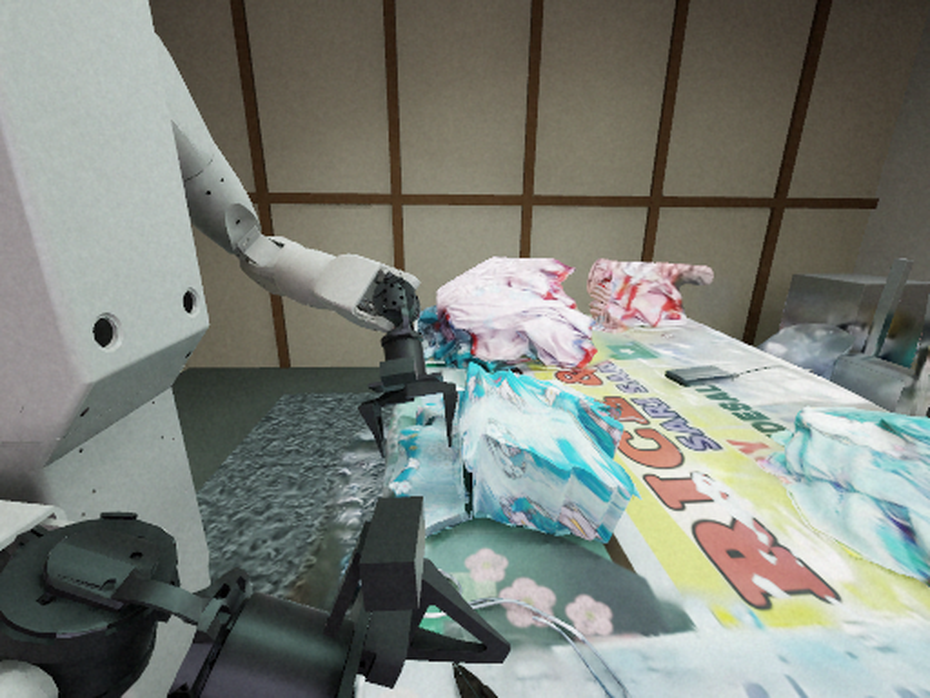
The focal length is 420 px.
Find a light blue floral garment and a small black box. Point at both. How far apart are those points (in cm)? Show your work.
Light blue floral garment: pixel (433, 449), depth: about 63.3 cm
Small black box: pixel (702, 377), depth: about 93.3 cm
Offset across the image: about 57.7 cm
Depth offset = 93.3 - 63.3 = 30.0 cm
Straight-line distance = sqrt(offset across the image^2 + depth offset^2) = sqrt(57.7^2 + 30.0^2) = 65.0 cm
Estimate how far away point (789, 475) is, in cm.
60.6
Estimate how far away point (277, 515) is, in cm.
168.1
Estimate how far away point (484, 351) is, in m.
0.98
